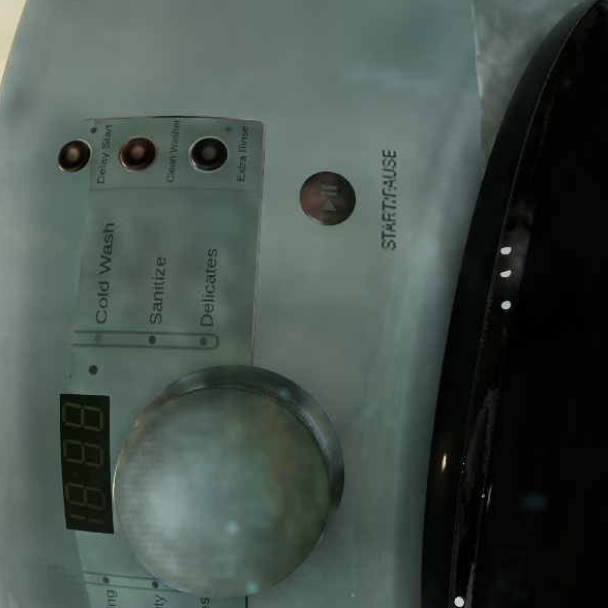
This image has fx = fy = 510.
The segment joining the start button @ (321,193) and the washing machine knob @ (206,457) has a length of 0.08 m.
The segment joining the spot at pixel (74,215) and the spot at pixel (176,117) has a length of 0.04 m.
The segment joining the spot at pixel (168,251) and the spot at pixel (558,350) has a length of 0.11 m.
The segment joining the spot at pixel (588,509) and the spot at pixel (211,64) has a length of 0.17 m.
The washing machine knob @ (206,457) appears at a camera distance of 0.10 m.
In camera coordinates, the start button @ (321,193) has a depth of 0.14 m.
